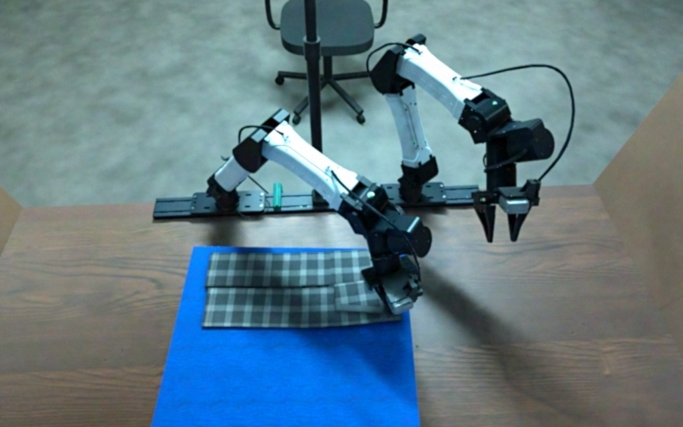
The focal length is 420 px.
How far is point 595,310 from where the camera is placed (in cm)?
103.8

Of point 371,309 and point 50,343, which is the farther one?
point 50,343

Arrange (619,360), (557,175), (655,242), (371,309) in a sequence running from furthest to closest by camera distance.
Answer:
1. (557,175)
2. (655,242)
3. (619,360)
4. (371,309)

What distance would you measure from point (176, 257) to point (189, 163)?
126.4 centimetres

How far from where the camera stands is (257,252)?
0.991 metres

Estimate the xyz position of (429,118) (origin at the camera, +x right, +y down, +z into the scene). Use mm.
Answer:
(514, -553, 2470)

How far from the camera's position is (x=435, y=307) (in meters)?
1.036

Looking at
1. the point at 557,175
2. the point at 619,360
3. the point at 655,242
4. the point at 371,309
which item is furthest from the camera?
the point at 557,175

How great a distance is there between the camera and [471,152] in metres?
2.323

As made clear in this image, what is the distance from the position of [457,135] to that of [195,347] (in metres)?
1.938

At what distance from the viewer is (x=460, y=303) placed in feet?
3.423

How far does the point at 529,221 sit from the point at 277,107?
1724 mm

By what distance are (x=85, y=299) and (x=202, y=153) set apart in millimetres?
1373

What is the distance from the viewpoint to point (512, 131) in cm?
77.0

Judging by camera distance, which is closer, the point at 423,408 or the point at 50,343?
the point at 423,408

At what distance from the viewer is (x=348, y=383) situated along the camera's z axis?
2.721 feet

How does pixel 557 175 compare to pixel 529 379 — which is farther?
pixel 557 175

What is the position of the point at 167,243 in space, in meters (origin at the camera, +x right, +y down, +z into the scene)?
(-0.463, 0.079, 1.128)

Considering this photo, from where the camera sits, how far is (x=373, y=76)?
3.152 ft

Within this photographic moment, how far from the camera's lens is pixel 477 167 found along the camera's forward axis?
2.264 m

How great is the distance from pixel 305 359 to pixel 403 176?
1.681 ft

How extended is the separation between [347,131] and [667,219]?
5.438 feet

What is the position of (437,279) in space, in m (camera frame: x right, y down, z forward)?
(0.245, 0.168, 1.078)
